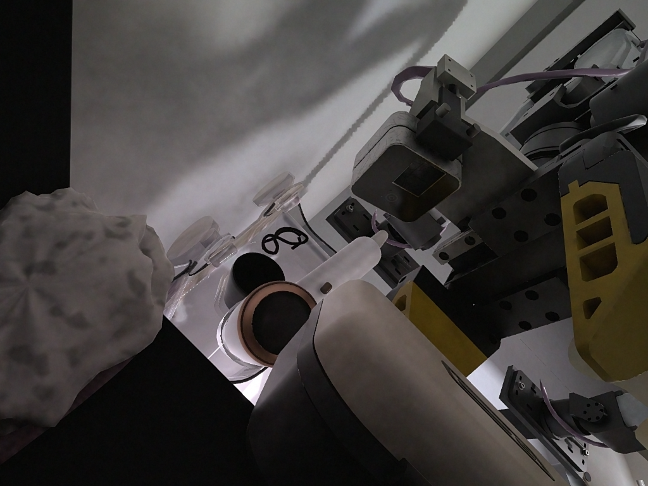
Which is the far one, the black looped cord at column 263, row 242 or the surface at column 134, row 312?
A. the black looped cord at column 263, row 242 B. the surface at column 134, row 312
A
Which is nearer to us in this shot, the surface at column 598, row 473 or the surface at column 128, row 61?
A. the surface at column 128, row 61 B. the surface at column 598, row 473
A
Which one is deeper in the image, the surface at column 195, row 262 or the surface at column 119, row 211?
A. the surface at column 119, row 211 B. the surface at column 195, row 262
B
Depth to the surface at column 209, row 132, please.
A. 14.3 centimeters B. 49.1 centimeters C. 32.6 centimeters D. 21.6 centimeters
D
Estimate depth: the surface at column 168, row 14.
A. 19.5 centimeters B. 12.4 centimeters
B
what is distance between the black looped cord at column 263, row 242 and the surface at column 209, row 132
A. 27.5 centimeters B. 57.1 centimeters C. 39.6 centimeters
A
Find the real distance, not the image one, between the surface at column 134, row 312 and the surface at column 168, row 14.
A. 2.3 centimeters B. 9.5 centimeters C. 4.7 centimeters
B
